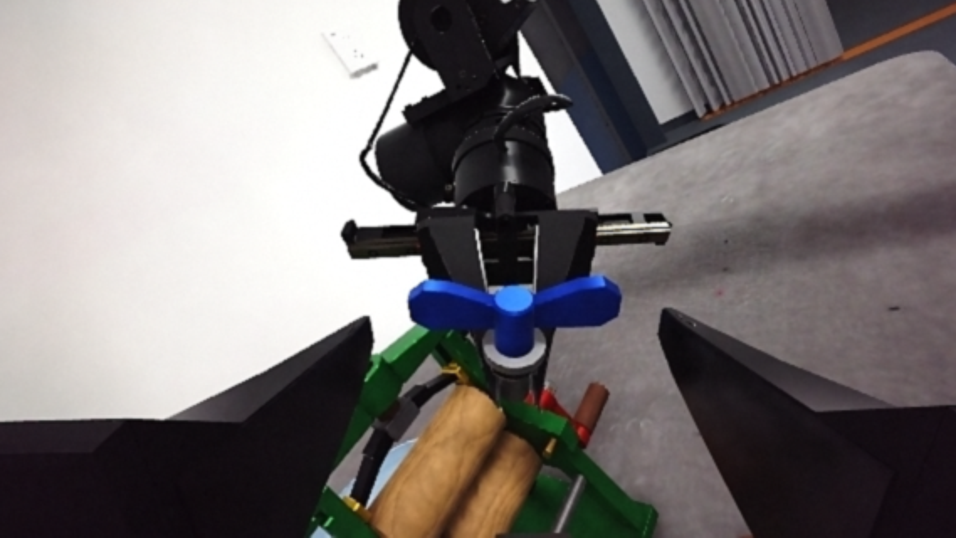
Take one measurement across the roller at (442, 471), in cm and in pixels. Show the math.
Physical size ≈ 3.8 cm
Opposite edges: (411, 449), (467, 489)
Size in the image = √((467 - 411)² + (489 - 449)²) = 69 px
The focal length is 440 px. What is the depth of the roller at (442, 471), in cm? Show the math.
Distance = focal length × physical size / size in the image = 440 × 3.8 / 69 = 24.2 cm
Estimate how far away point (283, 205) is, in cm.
67.7
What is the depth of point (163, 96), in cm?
59.7
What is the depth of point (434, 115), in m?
0.283
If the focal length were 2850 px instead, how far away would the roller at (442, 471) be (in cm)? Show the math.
Distance = focal length × physical size / size in the image = 2850 × 3.8 / 69 = 157.0 cm
